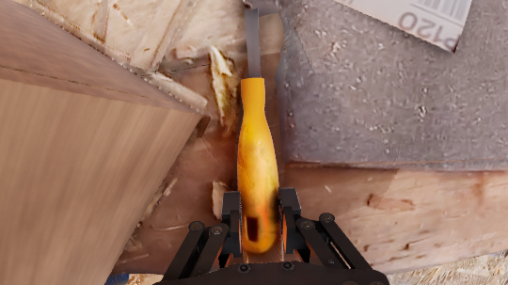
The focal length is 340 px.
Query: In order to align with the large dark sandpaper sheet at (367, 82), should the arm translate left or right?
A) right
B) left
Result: A
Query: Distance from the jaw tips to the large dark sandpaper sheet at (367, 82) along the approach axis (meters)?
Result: 0.026 m
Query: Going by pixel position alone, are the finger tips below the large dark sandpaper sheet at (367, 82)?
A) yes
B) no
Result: A
